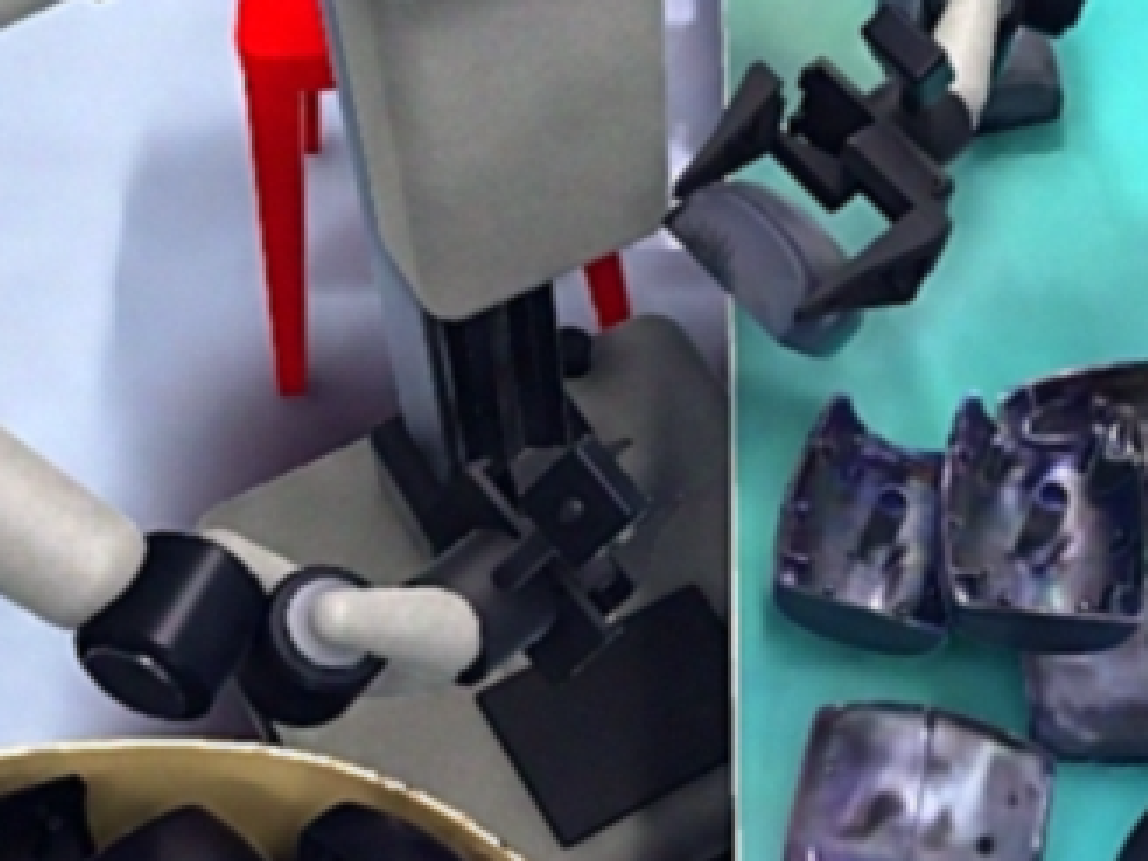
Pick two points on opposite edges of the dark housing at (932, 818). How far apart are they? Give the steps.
Actual span: about 12.0 cm
Endpoints: (794, 791), (1046, 841)
Span in pixels = sqrt((1046 - 794)^2 + (841 - 791)^2) = 257 px
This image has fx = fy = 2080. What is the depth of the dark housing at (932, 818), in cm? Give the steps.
Distance = focal length * actual span / span in pixels = 2080 * 12.0 / 257 = 97.1 cm
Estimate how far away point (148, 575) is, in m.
0.86
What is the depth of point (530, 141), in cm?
116.6
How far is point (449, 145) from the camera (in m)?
1.13
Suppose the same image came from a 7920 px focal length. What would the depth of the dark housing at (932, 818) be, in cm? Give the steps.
Distance = focal length * actual span / span in pixels = 7920 * 12.0 / 257 = 369.8 cm
